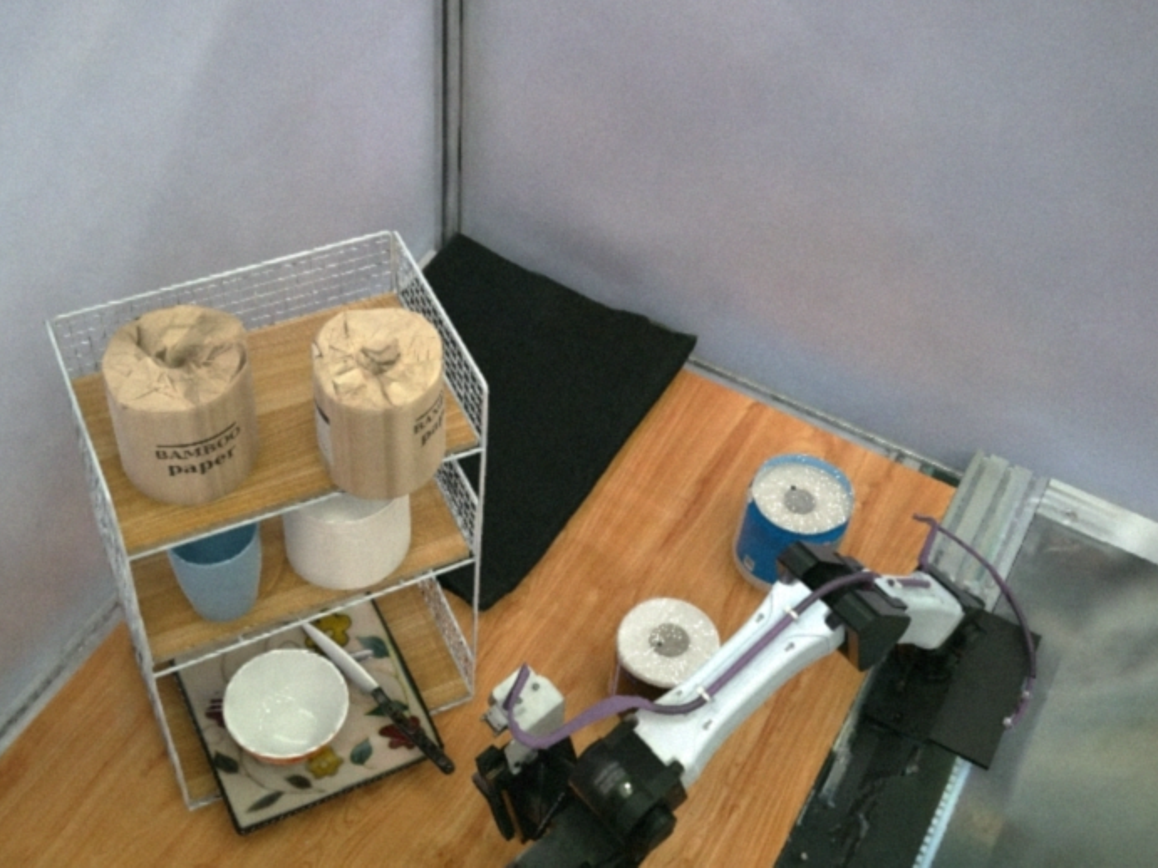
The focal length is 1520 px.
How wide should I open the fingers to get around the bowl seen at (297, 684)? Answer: 0.12 m
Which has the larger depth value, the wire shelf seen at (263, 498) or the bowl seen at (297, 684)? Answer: The bowl
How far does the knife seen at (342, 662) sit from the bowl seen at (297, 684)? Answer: 0.05 m
